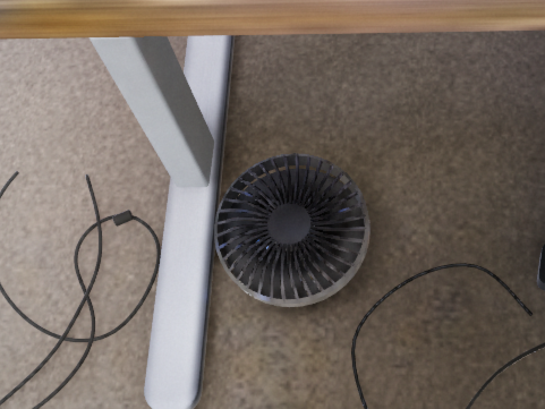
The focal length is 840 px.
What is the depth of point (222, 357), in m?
1.122
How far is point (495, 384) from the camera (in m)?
1.066
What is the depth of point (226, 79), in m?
1.295
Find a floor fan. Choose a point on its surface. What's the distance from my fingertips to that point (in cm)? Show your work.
Where the fingertips would meet: pixel (372, 280), depth ≈ 10.5 cm
Floor fan: pixel (312, 221), depth ≈ 110.3 cm
Forward = object depth − fingertip depth = 110.3 − 10.5 = 99.8 cm
Right of the fingertips ≈ -2.4 cm
Down from the fingertips ≈ 3.9 cm
Distance = √(forward² + right² + down²) = √(99.8² + (-2.4)² + 3.9²) = 99.9 cm
